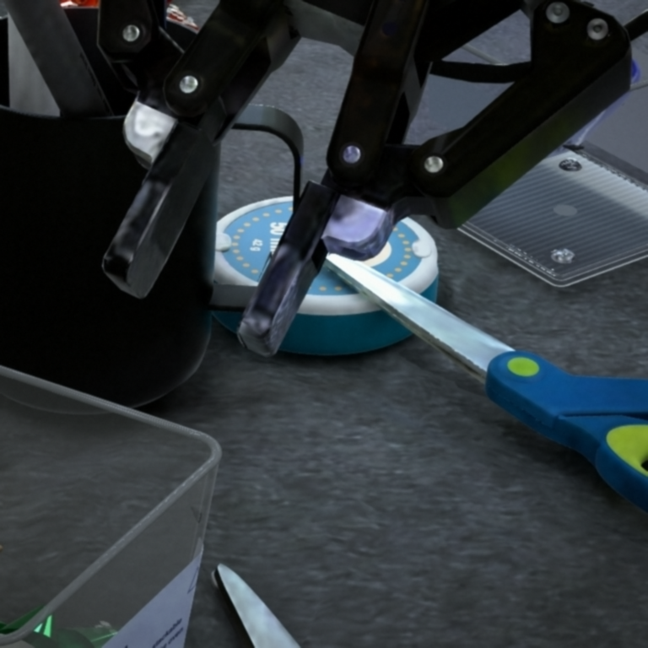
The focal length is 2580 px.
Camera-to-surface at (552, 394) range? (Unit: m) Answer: 0.774 m, roughly.
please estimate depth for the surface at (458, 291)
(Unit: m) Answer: 0.870 m from the camera.
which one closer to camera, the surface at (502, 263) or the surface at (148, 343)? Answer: Going with the surface at (148, 343).
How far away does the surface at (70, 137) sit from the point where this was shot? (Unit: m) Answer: Around 0.731 m.
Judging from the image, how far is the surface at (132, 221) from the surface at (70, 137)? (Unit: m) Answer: Close to 0.146 m.
